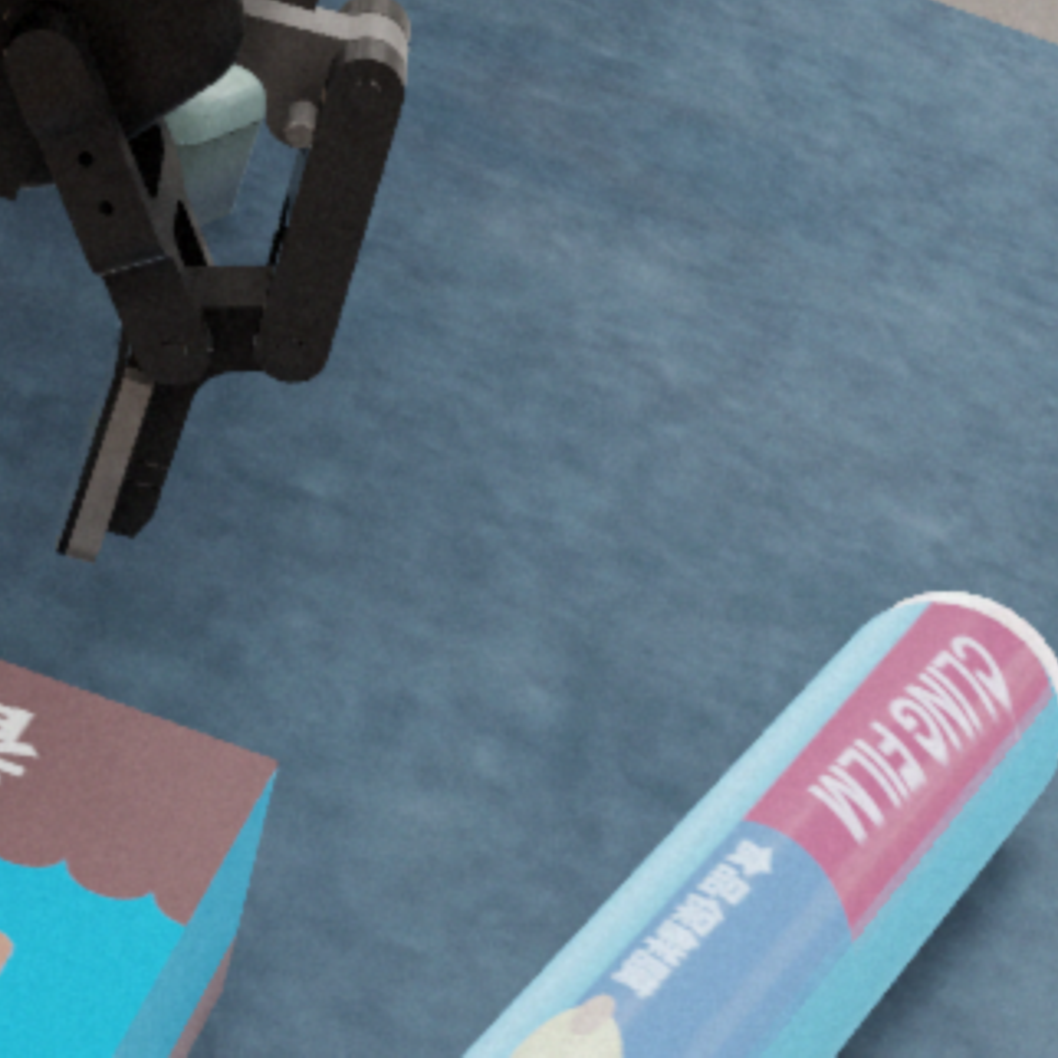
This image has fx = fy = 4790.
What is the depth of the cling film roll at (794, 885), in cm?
77.7
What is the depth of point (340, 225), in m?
0.76
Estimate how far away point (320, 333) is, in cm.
76.6
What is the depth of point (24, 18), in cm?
73.6
